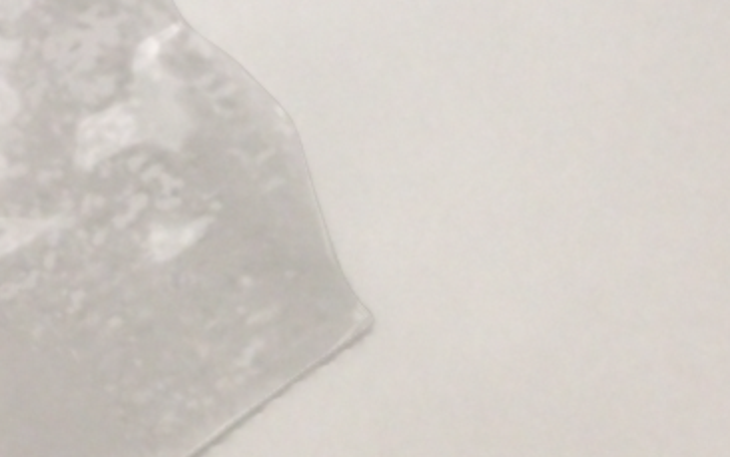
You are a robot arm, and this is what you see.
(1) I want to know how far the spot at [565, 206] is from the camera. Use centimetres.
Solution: 37.7 cm
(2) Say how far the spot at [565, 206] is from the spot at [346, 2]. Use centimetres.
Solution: 8.9 cm
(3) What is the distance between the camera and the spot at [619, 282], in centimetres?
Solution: 37.7 cm
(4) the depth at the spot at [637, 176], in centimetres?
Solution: 38.4 cm
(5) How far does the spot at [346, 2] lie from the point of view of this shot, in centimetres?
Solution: 37.0 cm
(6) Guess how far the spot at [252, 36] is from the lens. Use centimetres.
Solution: 36.1 cm
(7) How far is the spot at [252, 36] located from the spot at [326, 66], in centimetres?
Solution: 2.3 cm
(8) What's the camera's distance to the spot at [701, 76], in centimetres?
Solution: 39.5 cm
